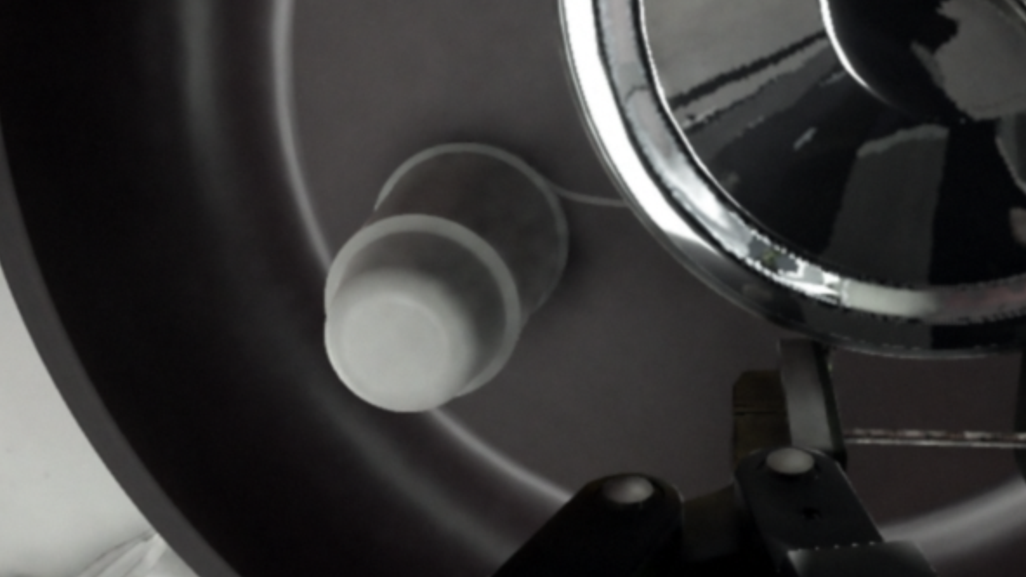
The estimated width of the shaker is four centimetres.
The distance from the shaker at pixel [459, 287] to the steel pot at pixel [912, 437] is nine centimetres.
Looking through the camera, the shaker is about twenty centimetres away.
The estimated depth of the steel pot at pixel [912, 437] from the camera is fifteen centimetres.
